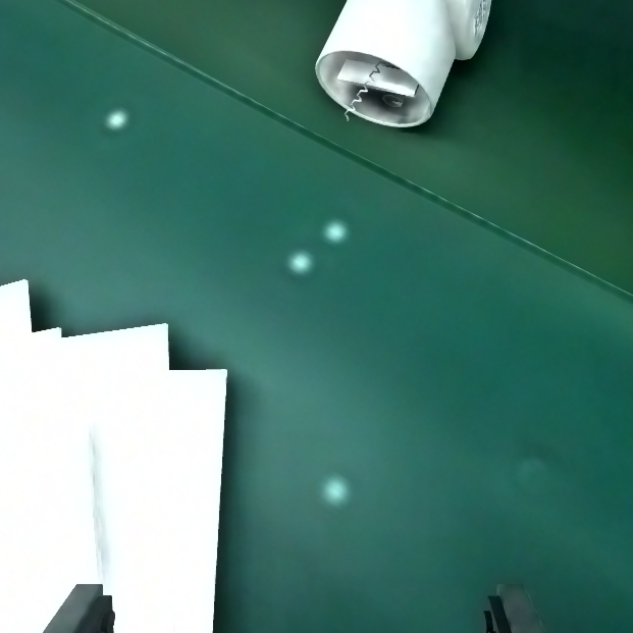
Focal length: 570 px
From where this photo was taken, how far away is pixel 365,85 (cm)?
18.9 cm
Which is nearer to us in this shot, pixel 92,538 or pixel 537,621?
pixel 537,621
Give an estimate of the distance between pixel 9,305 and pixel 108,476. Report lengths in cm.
6.3 cm
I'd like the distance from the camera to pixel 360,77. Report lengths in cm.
19.0 cm
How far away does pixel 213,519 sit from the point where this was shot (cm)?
17.0 cm
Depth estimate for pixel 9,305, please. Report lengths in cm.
18.8 cm
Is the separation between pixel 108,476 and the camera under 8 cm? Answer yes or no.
no
